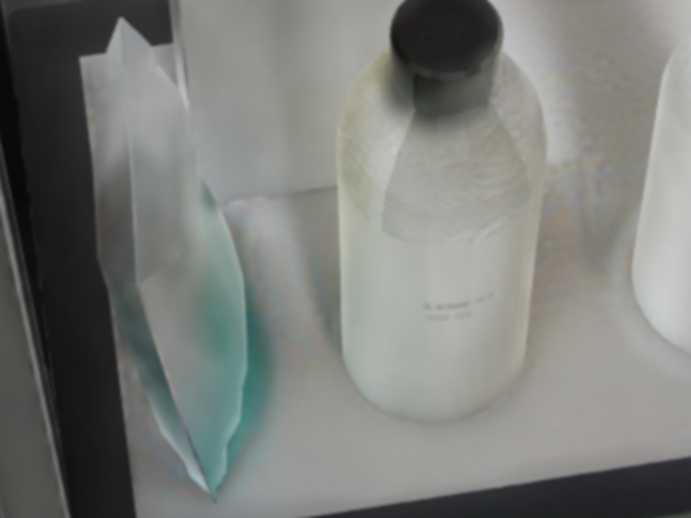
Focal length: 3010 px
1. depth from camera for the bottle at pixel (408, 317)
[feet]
4.0 feet.
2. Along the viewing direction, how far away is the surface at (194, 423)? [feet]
4.0 feet.
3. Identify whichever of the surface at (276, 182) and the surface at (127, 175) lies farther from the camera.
The surface at (276, 182).
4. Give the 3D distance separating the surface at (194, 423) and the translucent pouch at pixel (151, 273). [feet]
0.4 feet.
